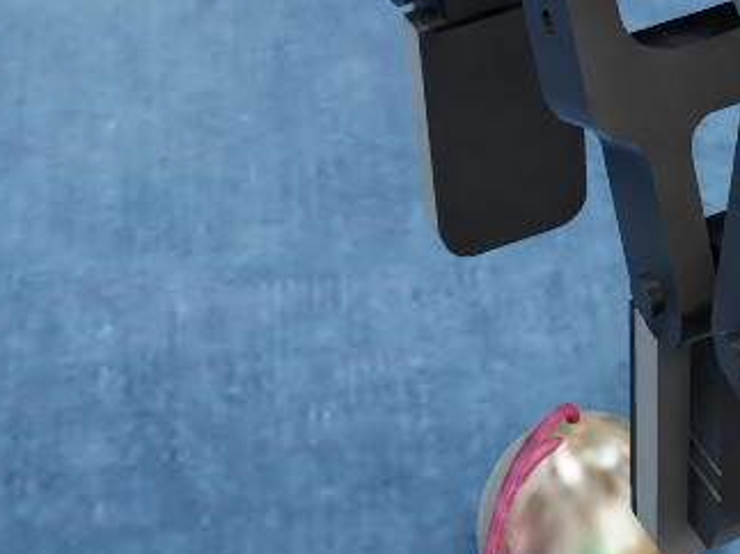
Along the camera's viewing axis, the point at (x=28, y=8) is 41.9 centimeters out.
Seen from the camera, the point at (x=92, y=545) lies at a depth of 30.7 centimeters.
A string stretched from the point at (x=498, y=472) to the point at (x=227, y=404) would measure 5.7 centimeters.
The camera sees the point at (x=227, y=404) at a depth of 32.7 centimeters.
Straight-line distance, the point at (x=365, y=282) to the point at (x=413, y=497): 5.0 centimeters.
The point at (x=365, y=282) sits 34.6 centimeters from the camera.
The range from the camera to the point at (x=413, y=497) is 30.8 centimeters.
Looking through the camera, the point at (x=505, y=149) is about 27.8 centimeters away.
